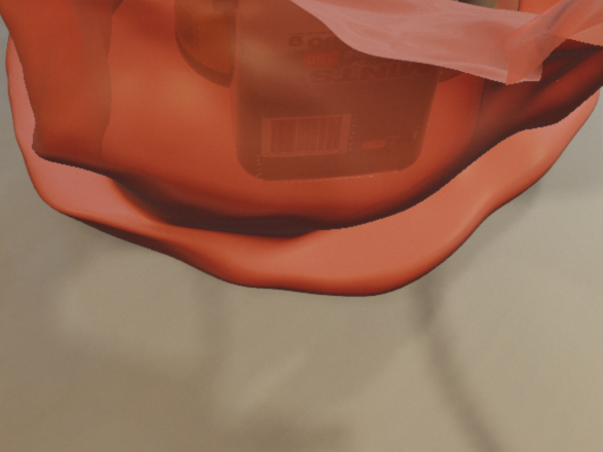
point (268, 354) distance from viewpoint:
388 mm.
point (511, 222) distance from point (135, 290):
121 mm.
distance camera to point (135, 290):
398 mm.
